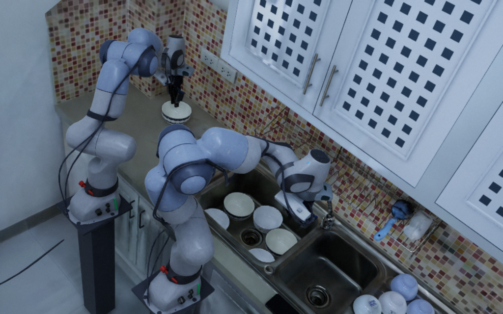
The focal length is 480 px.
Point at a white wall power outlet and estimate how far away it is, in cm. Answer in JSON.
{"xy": [206, 54], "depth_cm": 234.3}
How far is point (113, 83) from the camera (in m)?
1.65
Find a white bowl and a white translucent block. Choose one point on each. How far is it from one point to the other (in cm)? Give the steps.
White bowl: pixel (265, 218), depth: about 232.6 cm
White translucent block: pixel (410, 230), depth: about 168.6 cm
Offset across the image: about 49.5 cm
Depth offset = 232.6 - 168.6 = 64.0 cm
Distance = sqrt(offset across the image^2 + depth offset^2) = sqrt(49.5^2 + 64.0^2) = 80.9 cm
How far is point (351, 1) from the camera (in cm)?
132.9
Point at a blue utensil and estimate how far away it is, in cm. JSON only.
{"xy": [401, 206], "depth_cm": 178.0}
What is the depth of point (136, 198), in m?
2.20
